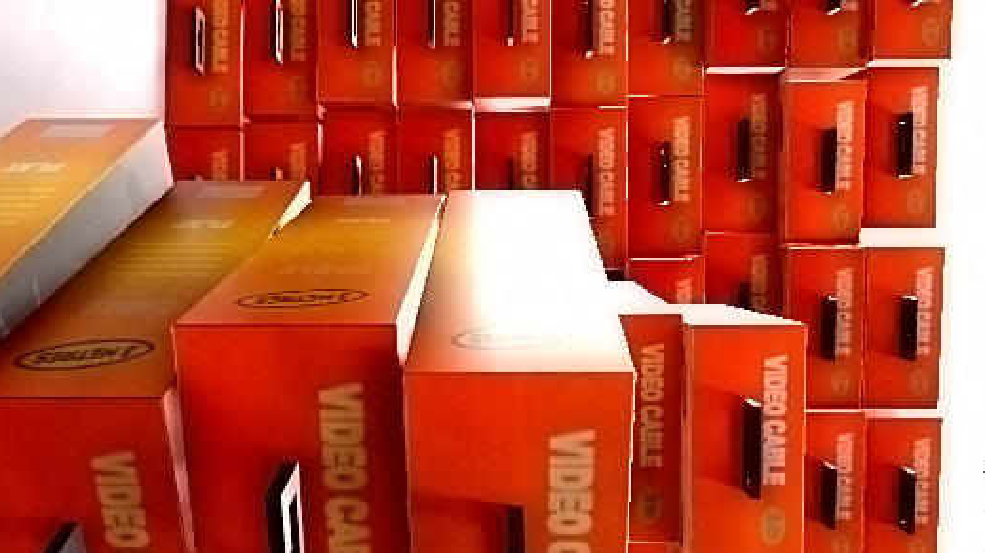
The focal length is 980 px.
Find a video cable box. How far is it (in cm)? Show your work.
Location: (731, 371)
Edges: (681, 435), (803, 435)
Size in the image = 803 − 681 = 122 px
True size ≈ 4.9 cm
Distance = focal length × true size / size in the image = 980 × 4.9 / 122 = 39.4 cm
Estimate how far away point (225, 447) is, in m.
0.205
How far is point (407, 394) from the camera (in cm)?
19.3
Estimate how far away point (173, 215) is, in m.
0.304
